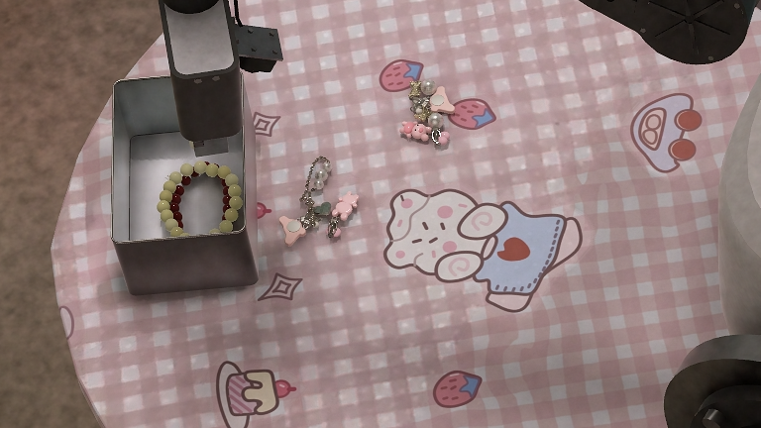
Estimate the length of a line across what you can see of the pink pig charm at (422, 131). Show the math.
Physical size ≈ 3.5 cm
Endpoints: (403, 127), (449, 138)
Size in the image = √((449 − 403)² + (138 − 127)²) = 47 px
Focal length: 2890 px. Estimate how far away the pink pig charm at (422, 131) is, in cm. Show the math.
Distance from the camera = focal length × physical size / size in the image = 2890 × 3.5 / 47 = 215.2 cm
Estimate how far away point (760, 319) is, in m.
1.365
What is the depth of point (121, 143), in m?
2.111
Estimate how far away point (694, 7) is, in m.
1.804
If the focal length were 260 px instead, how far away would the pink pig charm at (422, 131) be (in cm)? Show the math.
Distance from the camera = focal length × physical size / size in the image = 260 × 3.5 / 47 = 19.4 cm
